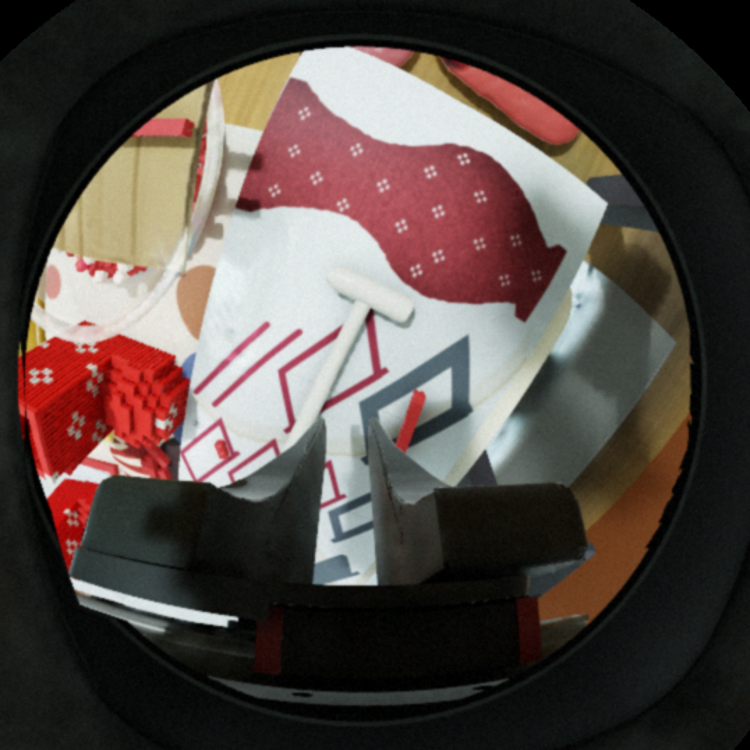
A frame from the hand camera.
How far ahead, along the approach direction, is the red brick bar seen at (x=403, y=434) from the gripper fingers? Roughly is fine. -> approx. 3cm
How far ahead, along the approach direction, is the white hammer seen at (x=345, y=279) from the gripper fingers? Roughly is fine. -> approx. 6cm
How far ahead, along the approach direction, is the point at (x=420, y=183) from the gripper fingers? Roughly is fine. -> approx. 9cm
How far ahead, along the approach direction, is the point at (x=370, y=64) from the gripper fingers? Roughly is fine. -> approx. 13cm
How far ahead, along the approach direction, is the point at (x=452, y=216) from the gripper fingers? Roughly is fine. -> approx. 8cm
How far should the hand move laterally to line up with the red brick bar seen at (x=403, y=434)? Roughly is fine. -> 3cm to the right
